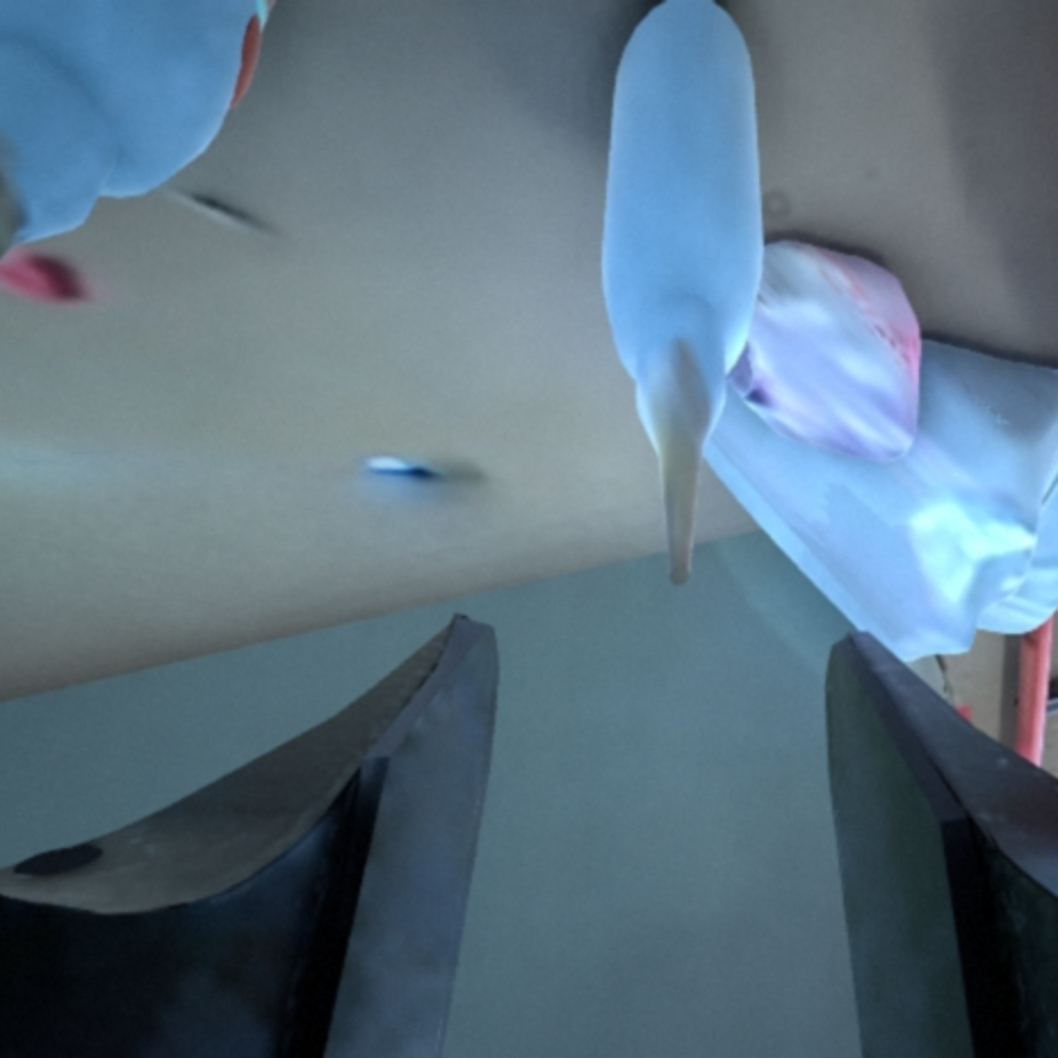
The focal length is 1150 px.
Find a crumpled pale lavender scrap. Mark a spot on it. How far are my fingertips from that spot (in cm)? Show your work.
Where the fingertips would meet: at (657, 619), depth ≈ 14.5 cm
Crumpled pale lavender scrap: at (810, 352), depth ≈ 24.1 cm
Ahead = object depth - fingertip depth = 24.1 - 14.5 = 9.6 cm
Right of the fingertips ≈ 3.2 cm
Down from the fingertips ≈ -5.0 cm
Straight-line distance = sqrt(ahead^2 + right^2 + down^2) = sqrt(9.6^2 + 3.2^2 + (-5.0)^2) = 11.3 cm
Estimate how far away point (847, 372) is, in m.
0.241
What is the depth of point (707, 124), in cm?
17.1
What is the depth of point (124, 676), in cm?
38.8
